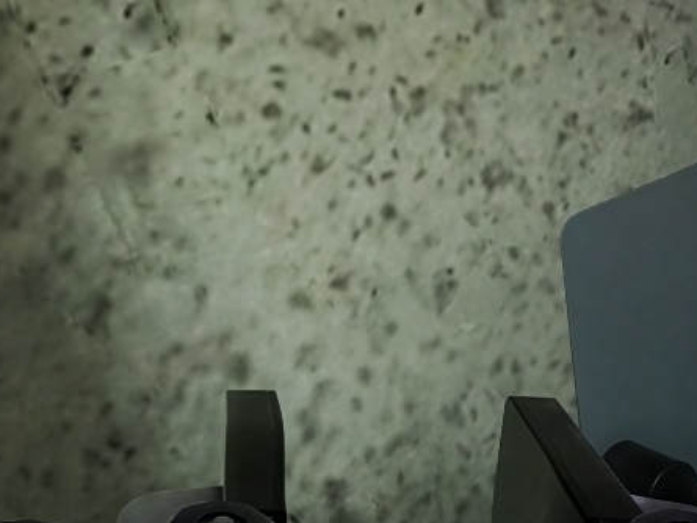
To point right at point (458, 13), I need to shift 30mm right and 52mm up.
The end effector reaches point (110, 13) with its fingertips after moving 41mm left, 55mm up and 68mm forward.
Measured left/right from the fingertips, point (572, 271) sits 63mm right.
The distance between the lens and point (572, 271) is 284mm.
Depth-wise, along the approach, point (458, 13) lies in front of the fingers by 103mm.
